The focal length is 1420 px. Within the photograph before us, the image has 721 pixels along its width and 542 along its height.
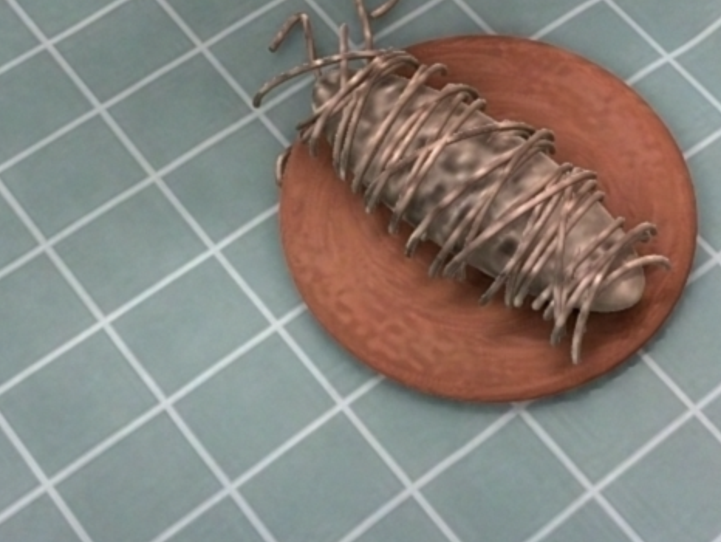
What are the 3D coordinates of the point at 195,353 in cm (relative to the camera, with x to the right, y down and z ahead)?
(-5.8, 2.9, 50.3)

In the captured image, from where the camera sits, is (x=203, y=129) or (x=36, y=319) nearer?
(x=36, y=319)

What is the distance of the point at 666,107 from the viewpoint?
545 mm

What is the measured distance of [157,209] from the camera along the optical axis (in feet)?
1.737

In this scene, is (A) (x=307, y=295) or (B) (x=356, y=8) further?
(B) (x=356, y=8)

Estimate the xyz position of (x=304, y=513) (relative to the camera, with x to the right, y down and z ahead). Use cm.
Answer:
(-1.9, 8.0, 47.5)

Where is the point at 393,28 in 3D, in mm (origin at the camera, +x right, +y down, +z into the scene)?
(13, -96, 565)

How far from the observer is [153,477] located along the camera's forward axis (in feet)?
1.583

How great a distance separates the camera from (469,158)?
496mm

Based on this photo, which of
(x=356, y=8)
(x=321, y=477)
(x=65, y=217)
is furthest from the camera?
(x=356, y=8)

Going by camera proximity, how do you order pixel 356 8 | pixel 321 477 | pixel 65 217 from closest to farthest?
pixel 321 477 → pixel 65 217 → pixel 356 8

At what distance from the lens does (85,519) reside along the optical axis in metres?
0.476

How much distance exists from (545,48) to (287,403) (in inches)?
6.83

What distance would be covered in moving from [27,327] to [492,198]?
0.558ft

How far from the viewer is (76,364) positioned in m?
0.502

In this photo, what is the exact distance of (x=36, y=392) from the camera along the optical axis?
49.8 centimetres

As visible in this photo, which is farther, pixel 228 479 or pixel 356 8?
pixel 356 8

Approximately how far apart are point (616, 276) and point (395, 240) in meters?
0.083

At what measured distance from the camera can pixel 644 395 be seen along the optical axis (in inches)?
19.34

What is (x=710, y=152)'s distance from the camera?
536mm

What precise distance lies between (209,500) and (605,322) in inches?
5.87

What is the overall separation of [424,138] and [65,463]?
0.165 metres

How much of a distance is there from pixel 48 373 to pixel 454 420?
0.464 ft
